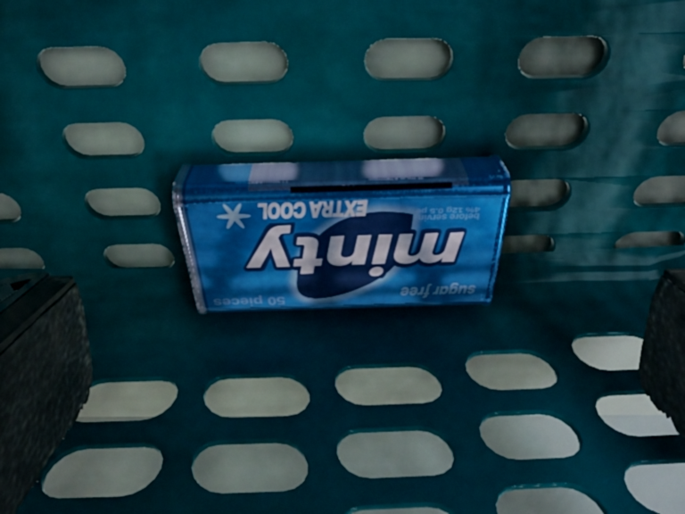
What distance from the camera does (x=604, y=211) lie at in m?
0.15

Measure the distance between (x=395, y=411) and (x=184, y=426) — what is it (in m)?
0.05

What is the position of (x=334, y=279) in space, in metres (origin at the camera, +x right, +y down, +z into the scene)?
(-0.002, 0.006, 0.140)

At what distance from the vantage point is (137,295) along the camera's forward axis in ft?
0.52

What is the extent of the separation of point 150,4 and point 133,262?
0.07 metres

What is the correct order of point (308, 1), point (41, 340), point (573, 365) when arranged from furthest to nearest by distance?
point (573, 365) → point (308, 1) → point (41, 340)

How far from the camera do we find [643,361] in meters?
0.09

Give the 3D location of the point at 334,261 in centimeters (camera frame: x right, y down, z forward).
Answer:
(-0.2, 0.1, 13.7)

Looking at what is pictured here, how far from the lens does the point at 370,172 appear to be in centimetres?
12.9

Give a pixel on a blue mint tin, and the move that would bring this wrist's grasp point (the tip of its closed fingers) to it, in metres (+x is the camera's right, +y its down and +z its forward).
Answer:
(334, 252), offset (-0.006, -0.013, 0.042)

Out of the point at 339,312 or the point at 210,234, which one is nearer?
the point at 210,234

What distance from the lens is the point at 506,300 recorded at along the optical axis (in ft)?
0.52

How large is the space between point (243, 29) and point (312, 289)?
0.06 meters

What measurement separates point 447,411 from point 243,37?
100mm

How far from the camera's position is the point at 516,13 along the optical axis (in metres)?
0.12

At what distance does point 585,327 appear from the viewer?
151mm

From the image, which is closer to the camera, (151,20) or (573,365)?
(151,20)

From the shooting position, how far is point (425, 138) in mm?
139
